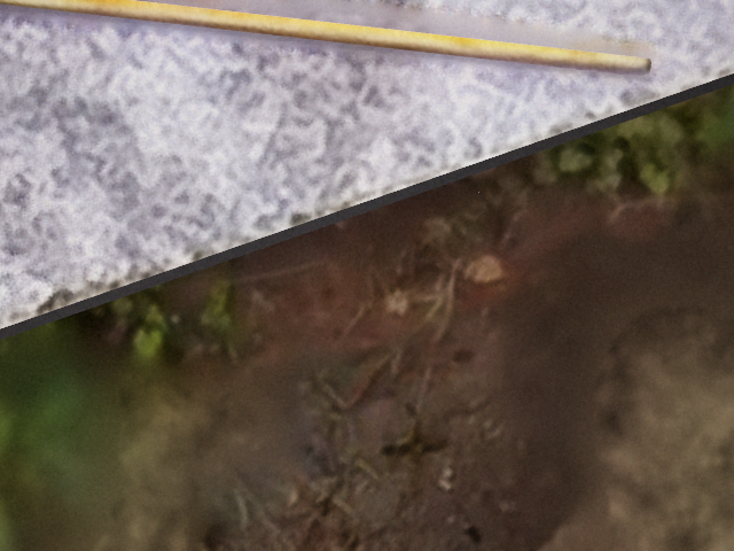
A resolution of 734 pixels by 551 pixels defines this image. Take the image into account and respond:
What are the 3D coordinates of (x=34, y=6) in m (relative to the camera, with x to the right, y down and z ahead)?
(-0.106, -0.085, 0.267)

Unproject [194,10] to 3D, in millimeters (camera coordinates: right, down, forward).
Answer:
(-54, -83, 266)

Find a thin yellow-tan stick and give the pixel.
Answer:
(131, 9)

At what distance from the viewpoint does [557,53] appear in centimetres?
26.7

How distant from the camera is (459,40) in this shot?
0.875ft

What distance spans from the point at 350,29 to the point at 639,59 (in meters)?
0.091

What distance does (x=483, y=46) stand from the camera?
0.267 m

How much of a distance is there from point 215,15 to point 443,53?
73 mm

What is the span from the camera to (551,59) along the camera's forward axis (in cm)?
26.7

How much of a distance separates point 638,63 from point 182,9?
0.471 feet

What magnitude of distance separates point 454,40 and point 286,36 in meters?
0.053

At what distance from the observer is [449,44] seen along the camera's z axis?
0.875ft

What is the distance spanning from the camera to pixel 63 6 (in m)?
0.266

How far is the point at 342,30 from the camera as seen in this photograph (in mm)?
266

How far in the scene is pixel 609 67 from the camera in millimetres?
268
